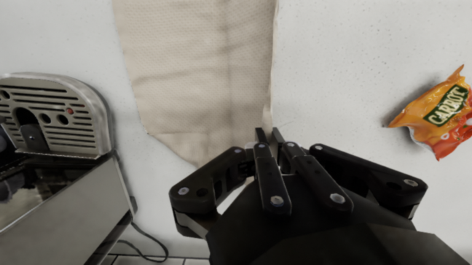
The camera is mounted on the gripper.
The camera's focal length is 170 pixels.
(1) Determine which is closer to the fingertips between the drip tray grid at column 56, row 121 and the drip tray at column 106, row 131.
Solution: the drip tray
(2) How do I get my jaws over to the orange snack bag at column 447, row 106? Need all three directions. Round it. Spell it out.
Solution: right twenty-seven centimetres, up one centimetre, forward eight centimetres
